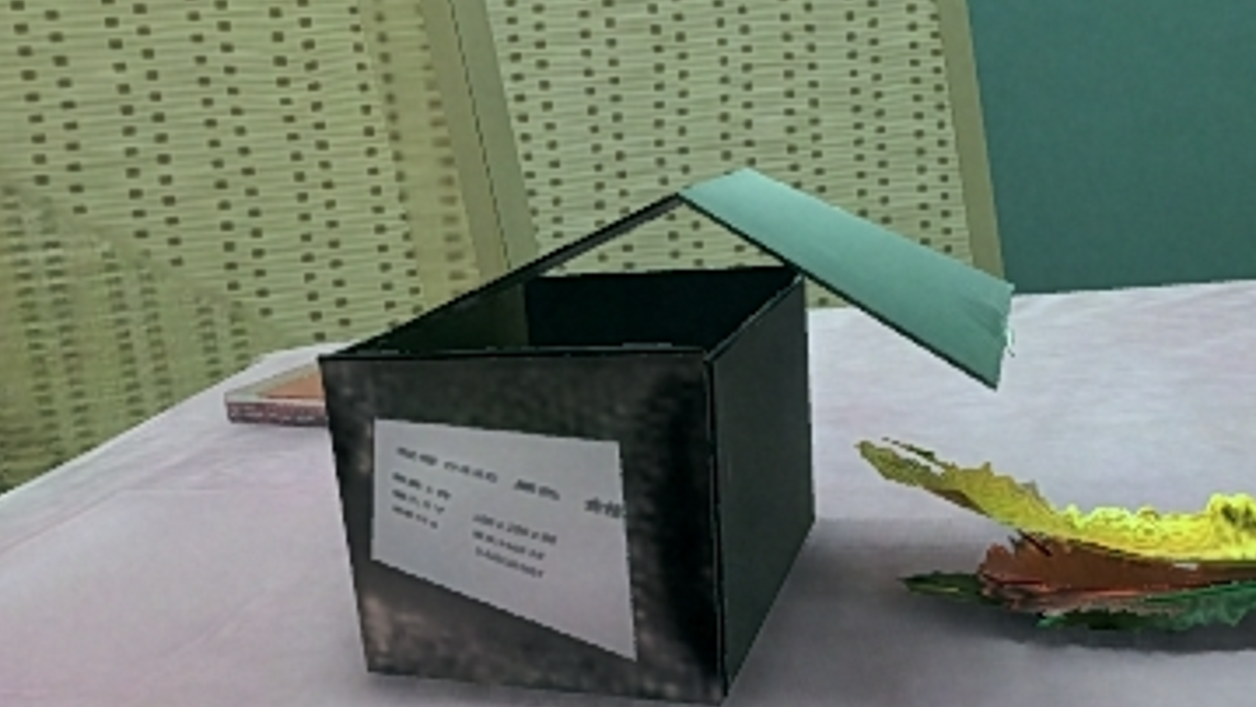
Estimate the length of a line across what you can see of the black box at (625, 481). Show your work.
Real size ≈ 18.5 cm
Opposite edges: (357, 604), (1010, 306)
Size in the image = √((1010 − 357)² + (604 − 306)²) = 718 px
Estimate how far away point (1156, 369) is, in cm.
49.8
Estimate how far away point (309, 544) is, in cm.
37.6
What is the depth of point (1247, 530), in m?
0.28
